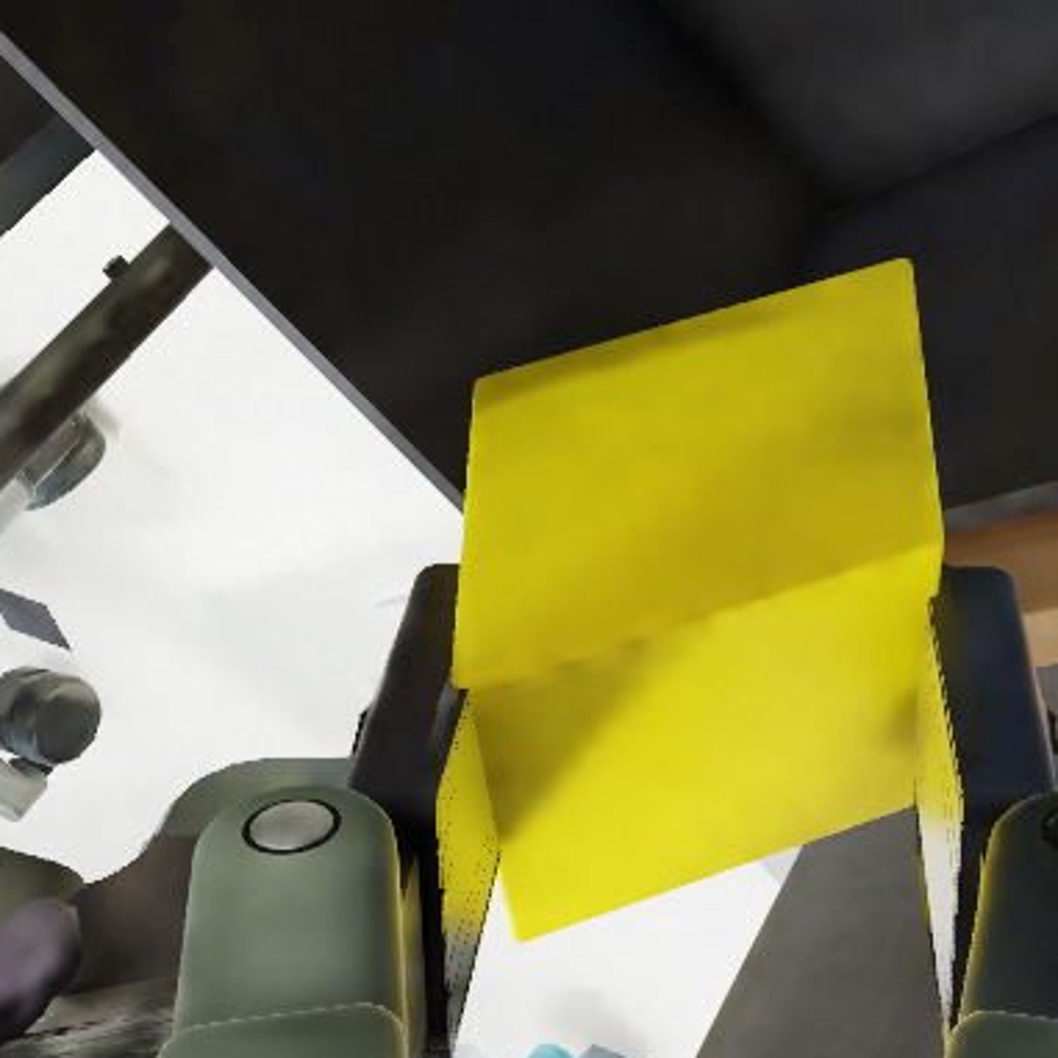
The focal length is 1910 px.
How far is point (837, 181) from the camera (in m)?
0.36
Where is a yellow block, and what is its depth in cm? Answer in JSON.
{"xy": [740, 556], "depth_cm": 14.4}
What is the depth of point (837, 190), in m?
0.36
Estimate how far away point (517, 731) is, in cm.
14.3
